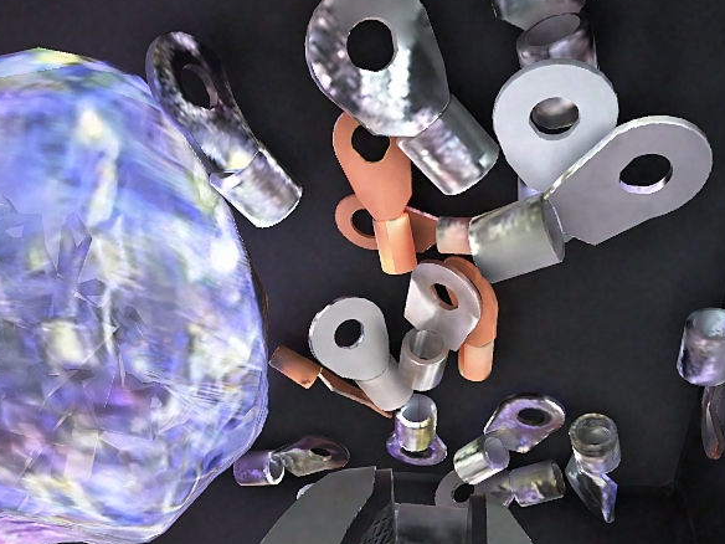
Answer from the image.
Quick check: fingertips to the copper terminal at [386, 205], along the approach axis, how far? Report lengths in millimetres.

58 millimetres

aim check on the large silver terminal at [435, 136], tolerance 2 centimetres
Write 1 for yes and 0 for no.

0

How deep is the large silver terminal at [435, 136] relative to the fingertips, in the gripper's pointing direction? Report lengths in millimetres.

49 millimetres

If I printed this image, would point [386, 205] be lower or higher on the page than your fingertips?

higher

